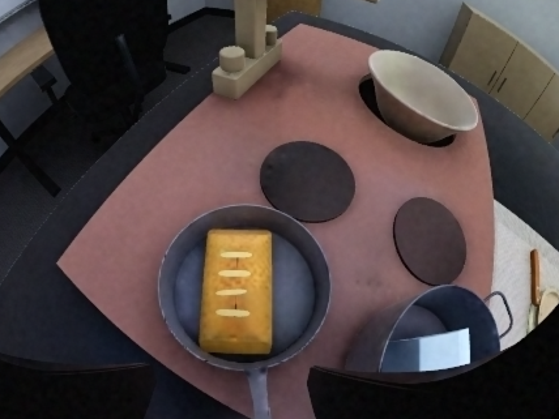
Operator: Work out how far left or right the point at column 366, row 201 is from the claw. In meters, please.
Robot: Approximately 0.128 m to the right.
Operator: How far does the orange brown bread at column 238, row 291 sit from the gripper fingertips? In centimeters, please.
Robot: Something like 7.8 cm.
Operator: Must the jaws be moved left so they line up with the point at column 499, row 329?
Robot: No
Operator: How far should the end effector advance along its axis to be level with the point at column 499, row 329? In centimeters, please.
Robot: I'd say 7.8 cm.
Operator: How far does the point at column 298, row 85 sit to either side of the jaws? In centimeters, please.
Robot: Approximately 8.3 cm to the right.
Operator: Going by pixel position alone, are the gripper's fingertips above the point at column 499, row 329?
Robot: No.
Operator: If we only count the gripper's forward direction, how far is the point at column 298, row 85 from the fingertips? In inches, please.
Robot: Approx. 11.6 in.
